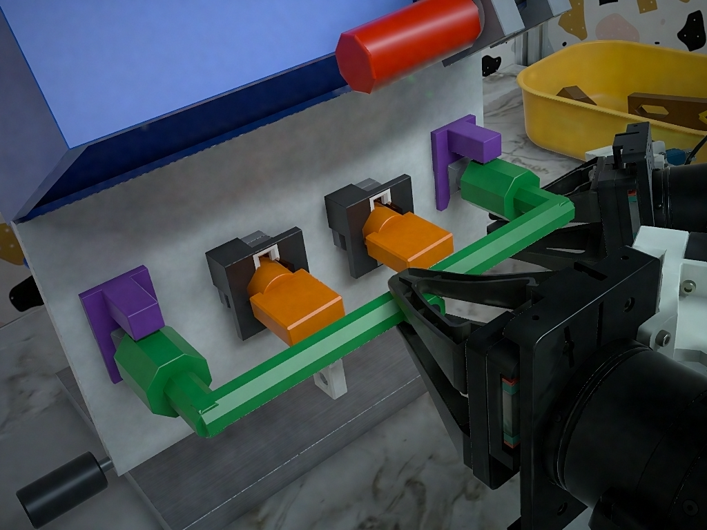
Straight-line distance, the long green bar at (171,381) to the red cylinder at (449,23): 17.4 centimetres.
From the viewpoint of this photo, the red cylinder at (449,23) is 21.0 centimetres away.
The estimated distance from the surface at (224,468) to the purple bracket at (126,304) is 17.2 centimetres.
The distance between the camera and the long green bar at (171,381) comes out to 30.5 centimetres.
